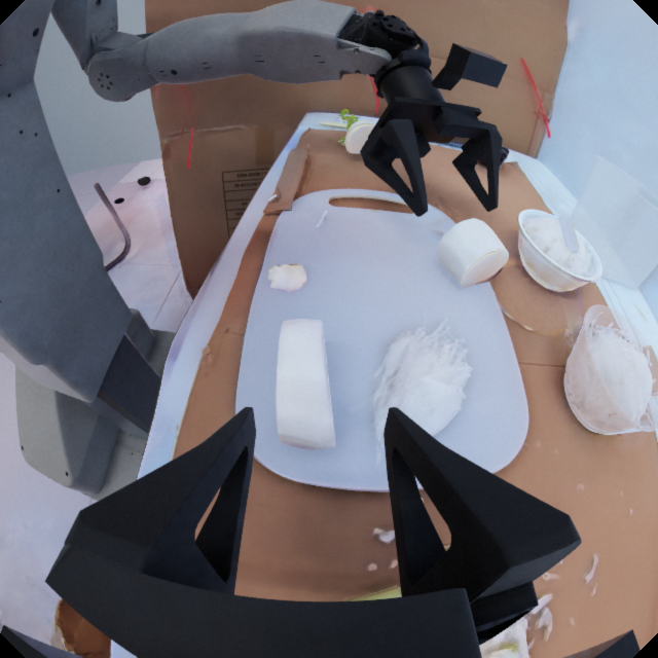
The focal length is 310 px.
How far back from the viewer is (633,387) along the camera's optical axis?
0.139m

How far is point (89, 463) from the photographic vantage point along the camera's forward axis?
0.486 metres

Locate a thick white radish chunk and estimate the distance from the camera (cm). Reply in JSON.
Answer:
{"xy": [300, 361], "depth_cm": 14.5}

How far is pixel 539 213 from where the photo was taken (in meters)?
0.290

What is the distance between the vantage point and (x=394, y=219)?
12.29 inches

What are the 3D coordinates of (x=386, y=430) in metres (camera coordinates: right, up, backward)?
(0.021, -0.038, -0.111)

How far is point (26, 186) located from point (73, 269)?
0.417ft

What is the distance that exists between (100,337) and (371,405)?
0.390 metres

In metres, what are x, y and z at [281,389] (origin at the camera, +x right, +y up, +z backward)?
(-0.022, -0.028, -0.142)

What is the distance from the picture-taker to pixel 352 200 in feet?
1.115

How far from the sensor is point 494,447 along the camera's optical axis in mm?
174

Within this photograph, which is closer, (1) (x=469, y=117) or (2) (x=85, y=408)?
(1) (x=469, y=117)

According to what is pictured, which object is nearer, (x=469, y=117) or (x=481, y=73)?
(x=481, y=73)

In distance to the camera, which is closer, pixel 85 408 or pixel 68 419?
pixel 68 419

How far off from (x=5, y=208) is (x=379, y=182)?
443 mm

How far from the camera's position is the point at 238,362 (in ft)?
0.690

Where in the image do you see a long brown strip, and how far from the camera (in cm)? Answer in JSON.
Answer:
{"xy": [291, 174], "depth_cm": 35.4}

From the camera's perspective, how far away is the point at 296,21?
20.8 cm

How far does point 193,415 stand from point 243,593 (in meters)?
0.117
